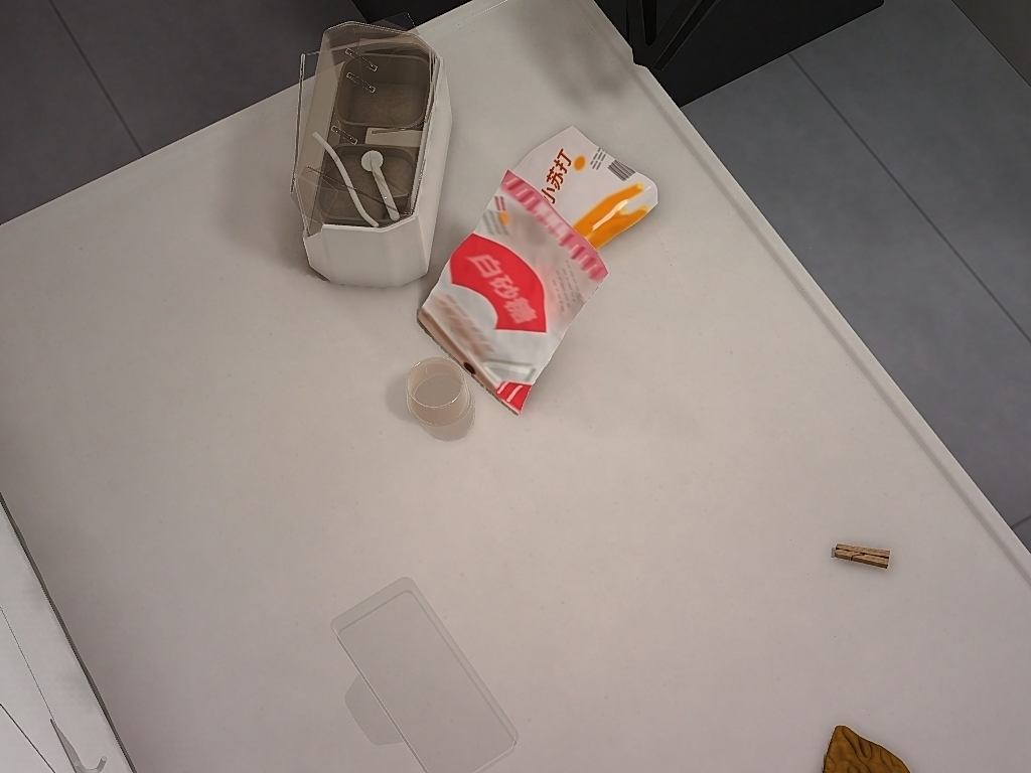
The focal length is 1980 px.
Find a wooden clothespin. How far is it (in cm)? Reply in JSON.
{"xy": [866, 554], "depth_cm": 135.7}
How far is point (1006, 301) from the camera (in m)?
2.408
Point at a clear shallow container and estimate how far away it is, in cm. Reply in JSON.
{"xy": [420, 710], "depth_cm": 132.2}
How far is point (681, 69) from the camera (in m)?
2.505
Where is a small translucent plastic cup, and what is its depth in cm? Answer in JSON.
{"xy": [434, 406], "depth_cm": 140.5}
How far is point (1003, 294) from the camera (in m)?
2.413
